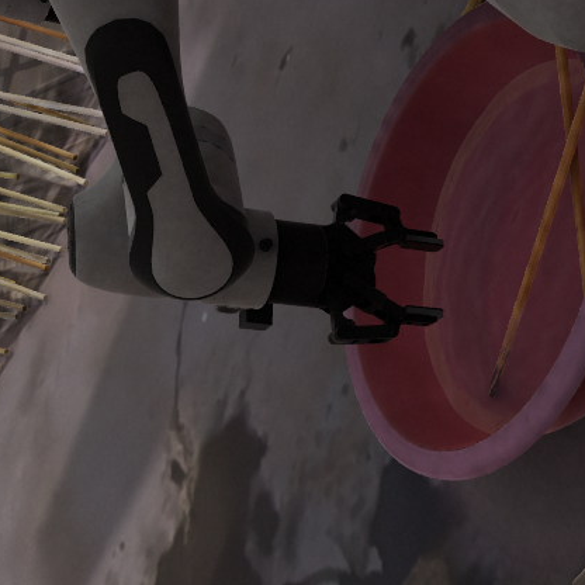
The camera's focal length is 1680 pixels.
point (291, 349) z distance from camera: 2.32 metres
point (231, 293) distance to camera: 1.46 metres
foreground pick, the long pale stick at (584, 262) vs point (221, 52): the long pale stick at (584, 262)
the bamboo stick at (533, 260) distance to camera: 1.68 metres
